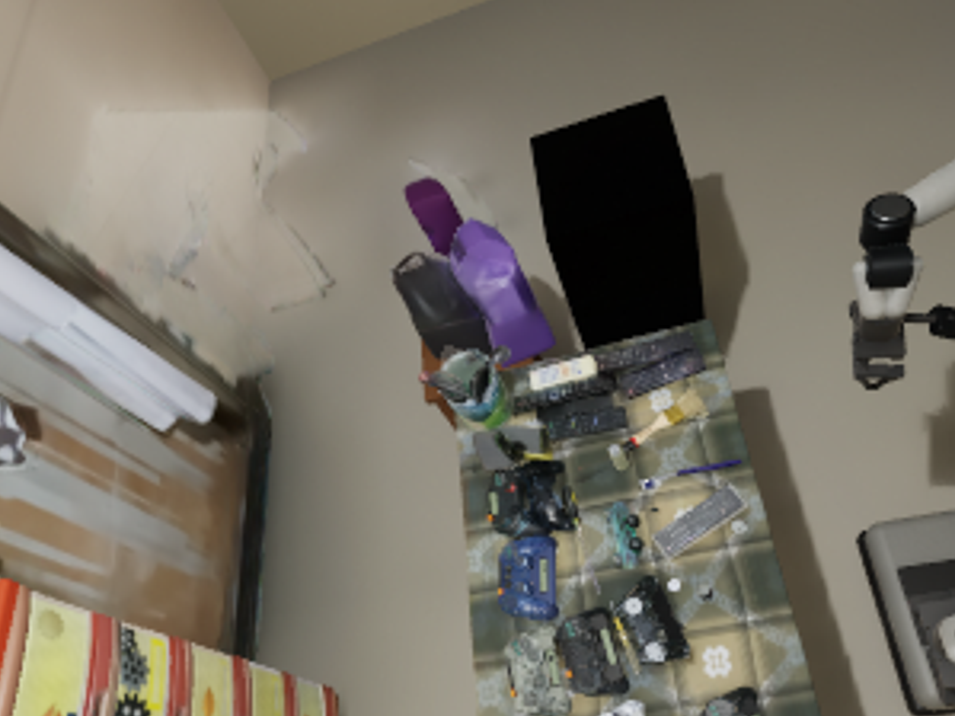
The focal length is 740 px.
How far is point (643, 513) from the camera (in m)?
1.400
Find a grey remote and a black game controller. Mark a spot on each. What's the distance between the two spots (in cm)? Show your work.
Grey remote: pixel (717, 503), depth ≈ 134.6 cm
Black game controller: pixel (589, 653), depth ≈ 128.0 cm
Gap across the image ≈ 35.0 cm
Depth gap = 134.6 − 128.0 = 6.6 cm
Total distance = √(gap across the image² + depth gap²) = √(35.0² + 6.6²) = 35.6 cm
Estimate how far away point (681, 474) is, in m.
1.402
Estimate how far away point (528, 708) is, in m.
1.272
